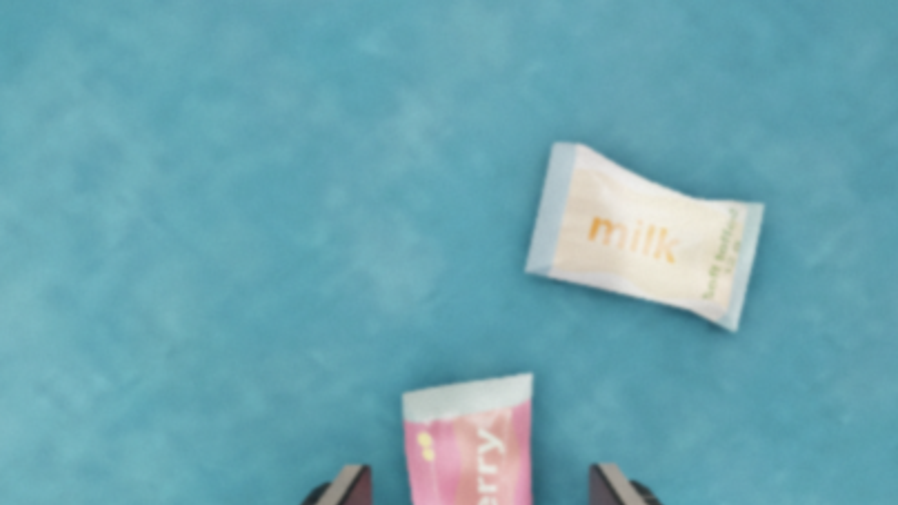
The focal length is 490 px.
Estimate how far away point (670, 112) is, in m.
0.162
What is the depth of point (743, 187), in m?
0.163
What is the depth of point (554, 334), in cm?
16.6
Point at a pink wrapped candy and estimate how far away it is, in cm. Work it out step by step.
Pixel: (465, 477)
Endpoints: (409, 468), (530, 468)
Span in the image = 530 − 409 = 121 px
Physical span ≈ 4.0 cm
Distance = focal length × physical span / span in the image = 490 × 4.0 / 121 = 16.2 cm
